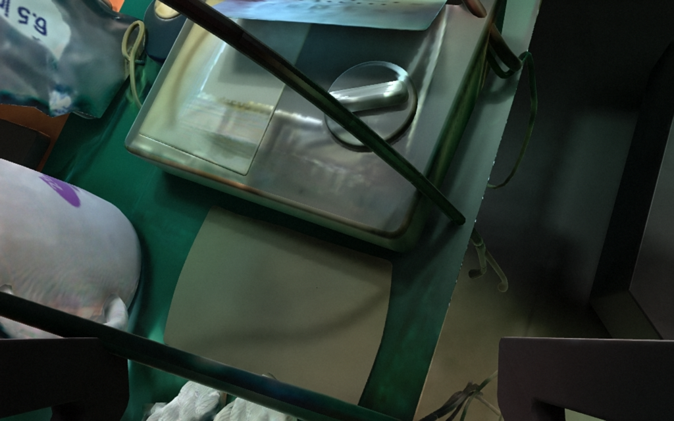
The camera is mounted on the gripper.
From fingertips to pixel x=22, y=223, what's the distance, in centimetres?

13.4 centimetres away.

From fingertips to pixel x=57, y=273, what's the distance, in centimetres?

13.3 centimetres away.

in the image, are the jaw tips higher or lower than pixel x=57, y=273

The jaw tips are lower in the image.

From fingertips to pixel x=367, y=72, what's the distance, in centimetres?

12.2 centimetres away.

